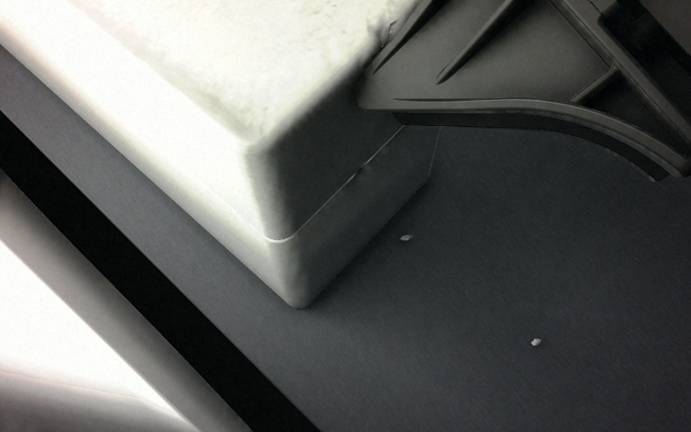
Question: Say the depth of the point at 37,137. Use a full sentence.
Answer: The point at 37,137 lies at roughly 43.1 centimetres from the camera.

Question: Is the point at 273,283 out past 70 centimetres from the camera? Return a boolean.
Answer: False

Question: Estimate the camera's range to the point at 192,14. Use a full sentence.
Answer: The distance from the camera to the point at 192,14 is 22.1 centimetres.

